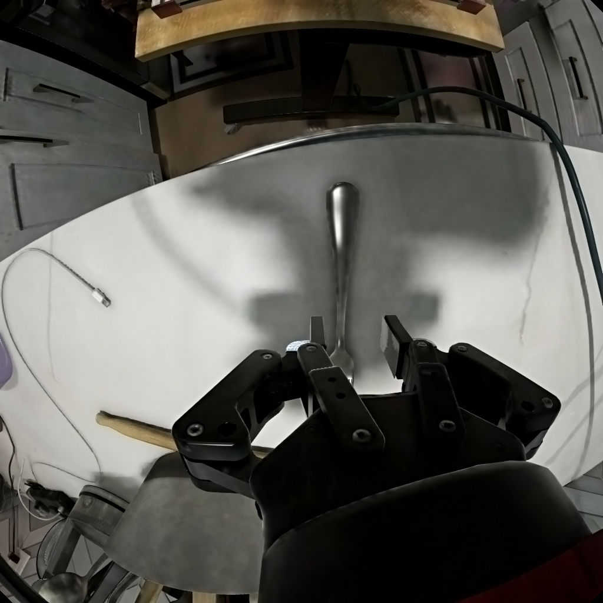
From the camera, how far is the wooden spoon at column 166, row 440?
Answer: about 0.250 metres
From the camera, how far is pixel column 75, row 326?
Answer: about 0.226 metres
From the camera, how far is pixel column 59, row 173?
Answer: about 0.416 metres
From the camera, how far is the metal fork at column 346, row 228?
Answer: about 0.189 metres
